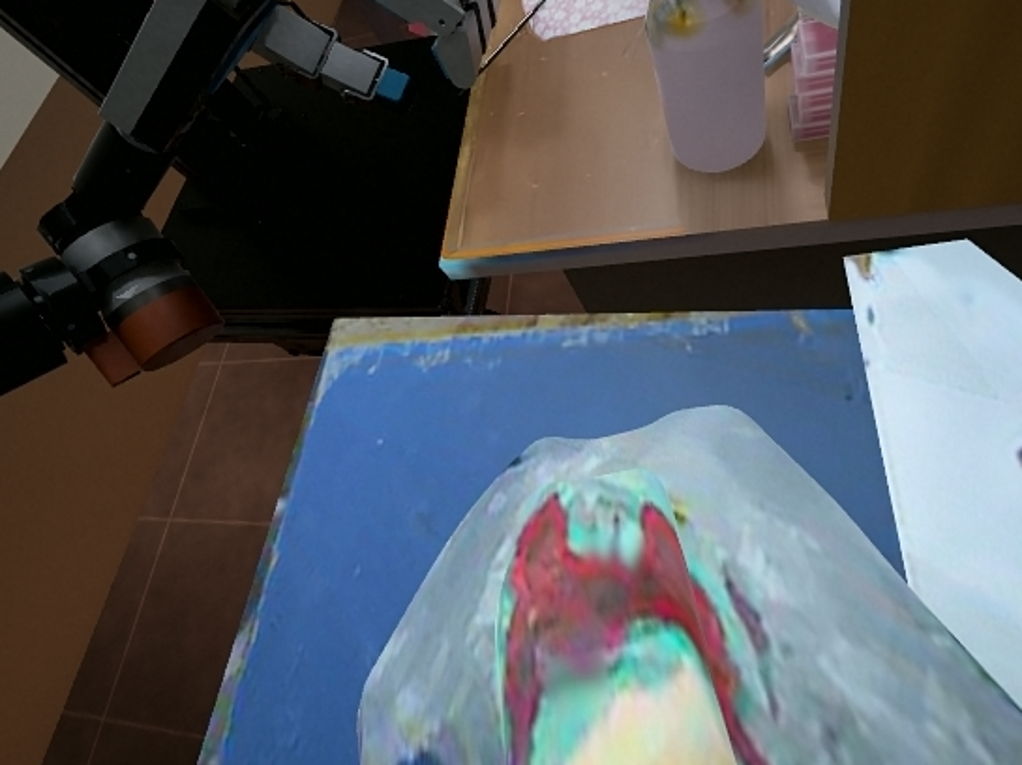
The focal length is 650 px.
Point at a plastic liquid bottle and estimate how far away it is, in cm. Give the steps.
Position in the image: (702, 90)
Edge pixels: (652, 66), (762, 63)
Span in the image = sqrt((762 - 652)**2 + (66 - 63)**2) = 110 px
Actual span ~ 4.7 cm
Depth = focal length * actual span / span in the image = 650 * 4.7 / 110 = 27.8 cm
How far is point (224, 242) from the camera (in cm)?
102.3
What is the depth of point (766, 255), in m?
0.34
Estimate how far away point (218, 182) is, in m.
1.01
